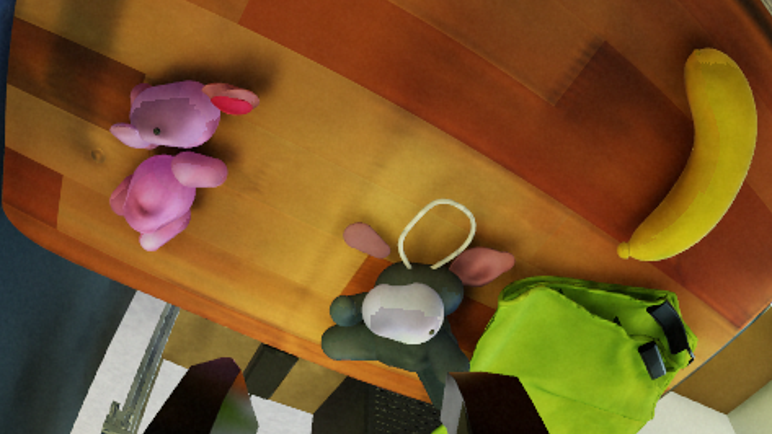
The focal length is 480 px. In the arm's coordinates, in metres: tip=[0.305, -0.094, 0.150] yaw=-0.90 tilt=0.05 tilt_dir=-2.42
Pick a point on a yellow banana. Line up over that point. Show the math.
Yellow banana: pixel (687, 199)
Spot straight below the gripper: (361, 203)
Error right in the image ≈ 0.123 m
Error up in the image ≈ 0.016 m
Image right, in the arm's axes = (cos(yaw), sin(yaw)) = (cos(-0.90), sin(-0.90)) = (0.622, -0.783)
Image up, in the arm's axes = (-sin(yaw), cos(yaw)) = (0.783, 0.622)
Move = error right × image right + error up × image up = 0.123 × (0.622, -0.783) + 0.016 × (0.783, 0.622) = (0.089, -0.086) m
New position = tip + move = (0.305, -0.094) + (0.089, -0.086) = (0.394, -0.180) m
Length of the move = √(0.089² + (-0.086)²) = 0.124 m
Lined up before moving (within 0.02 m)? 0.124 ≥ 0.02, so no
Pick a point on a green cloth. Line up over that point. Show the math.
Green cloth: pixel (541, 327)
Spot straight below the gripper: (361, 203)
Error right in the image ≈ 0.080 m
Error up in the image ≈ -0.061 m
Image right, in the arm's axes = (cos(yaw), sin(yaw)) = (cos(-0.90), sin(-0.90)) = (0.622, -0.783)
Image up, in the arm's axes = (-sin(yaw), cos(yaw)) = (0.783, 0.622)
Move = error right × image right + error up × image up = 0.080 × (0.622, -0.783) + (-0.061) × (0.783, 0.622) = (0.002, -0.101) m
New position = tip + move = (0.305, -0.094) + (0.002, -0.101) = (0.307, -0.195) m
Length of the move = √(0.002² + (-0.101)²) = 0.101 m
Lined up before moving (within 0.02 m)? 0.101 ≥ 0.02, so no
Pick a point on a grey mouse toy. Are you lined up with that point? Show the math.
Grey mouse toy: pixel (400, 328)
Spot straight below the gripper: (361, 203)
Error right in the image ≈ 0.015 m
Error up in the image ≈ -0.032 m
Image right, in the arm's axes = (cos(yaw), sin(yaw)) = (cos(-0.90), sin(-0.90)) = (0.622, -0.783)
Image up, in the arm's axes = (-sin(yaw), cos(yaw)) = (0.783, 0.622)
Move = error right × image right + error up × image up = 0.015 × (0.622, -0.783) + (-0.032) × (0.783, 0.622) = (-0.016, -0.032) m
New position = tip + move = (0.305, -0.094) + (-0.016, -0.032) = (0.289, -0.126) m
Length of the move = √((-0.016)² + (-0.032)²) = 0.036 m
Lined up (within 0.02 m)? 0.036 ≥ 0.02, so no
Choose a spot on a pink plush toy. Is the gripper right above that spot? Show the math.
Pink plush toy: pixel (164, 124)
Spot straight below the gripper: (361, 203)
Error right in the image ≈ -0.060 m
Error up in the image ≈ 0.044 m
Image right, in the arm's axes = (cos(yaw), sin(yaw)) = (cos(-0.90), sin(-0.90)) = (0.622, -0.783)
Image up, in the arm's axes = (-sin(yaw), cos(yaw)) = (0.783, 0.622)
Move = error right × image right + error up × image up = -0.060 × (0.622, -0.783) + 0.044 × (0.783, 0.622) = (-0.003, 0.074) m
New position = tip + move = (0.305, -0.094) + (-0.003, 0.074) = (0.302, -0.020) m
Length of the move = √((-0.003)² + 0.074²) = 0.074 m
Lined up (within 0.02 m)? 0.074 ≥ 0.02, so no
